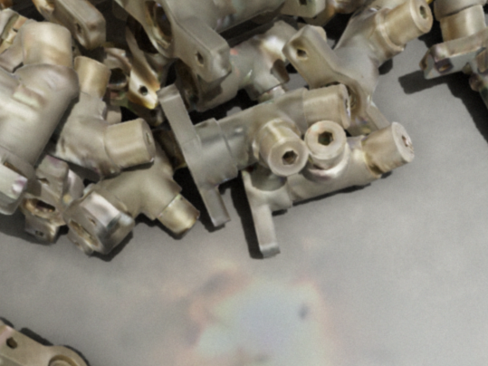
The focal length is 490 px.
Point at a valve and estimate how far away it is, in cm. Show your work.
Pixel: (268, 190)
Endpoints: (252, 217), (377, 130)
Apparent span = sqrt((377 - 252)^2 + (217 - 130)^2) = 152 px
True span ≈ 3.7 cm
Distance from the camera = focal length * true span / apparent span = 490 * 3.7 / 152 = 11.9 cm
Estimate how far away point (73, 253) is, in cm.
14.0
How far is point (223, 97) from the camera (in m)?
0.126
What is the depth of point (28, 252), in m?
0.143
